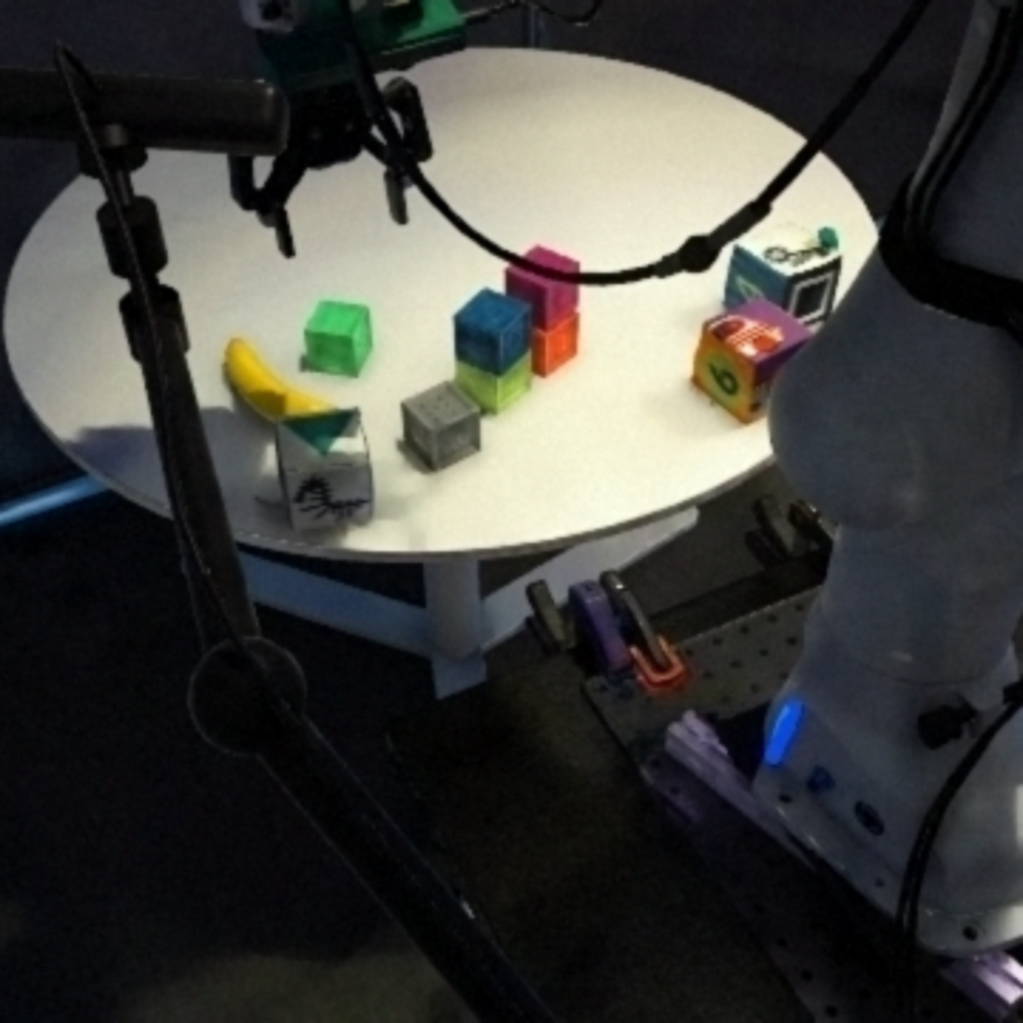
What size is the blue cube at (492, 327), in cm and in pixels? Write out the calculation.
Actual size: about 7.4 cm
Edges: (477, 369), (505, 296)
Size in pixels = sqrt((505 - 477)^2 + (369 - 296)^2) = 78 px
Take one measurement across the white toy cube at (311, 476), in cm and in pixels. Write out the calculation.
Actual size: about 10.5 cm
Edges: (305, 412), (317, 528)
Size in pixels = sqrt((317 - 305)^2 + (528 - 412)^2) = 117 px
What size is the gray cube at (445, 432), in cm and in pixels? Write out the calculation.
Actual size: about 7.5 cm
Edges: (424, 389), (459, 459)
Size in pixels = sqrt((459 - 424)^2 + (459 - 389)^2) = 78 px
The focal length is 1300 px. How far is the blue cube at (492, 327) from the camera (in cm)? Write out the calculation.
Depth = focal length * actual size / size in pixels = 1300 * 7.4 / 78 = 123.3 cm
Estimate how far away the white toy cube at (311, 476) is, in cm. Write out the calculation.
Depth = focal length * actual size / size in pixels = 1300 * 10.5 / 117 = 116.7 cm
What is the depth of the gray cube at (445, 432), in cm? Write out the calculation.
Depth = focal length * actual size / size in pixels = 1300 * 7.5 / 78 = 125.0 cm
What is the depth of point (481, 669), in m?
1.962
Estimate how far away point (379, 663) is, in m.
2.017
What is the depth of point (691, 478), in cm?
120.1
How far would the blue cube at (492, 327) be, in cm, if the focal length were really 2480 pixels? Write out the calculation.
Depth = focal length * actual size / size in pixels = 2480 * 7.4 / 78 = 235.3 cm
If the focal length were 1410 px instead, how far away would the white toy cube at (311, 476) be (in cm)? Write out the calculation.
Depth = focal length * actual size / size in pixels = 1410 * 10.5 / 117 = 126.5 cm
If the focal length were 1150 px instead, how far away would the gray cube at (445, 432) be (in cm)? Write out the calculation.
Depth = focal length * actual size / size in pixels = 1150 * 7.5 / 78 = 110.6 cm
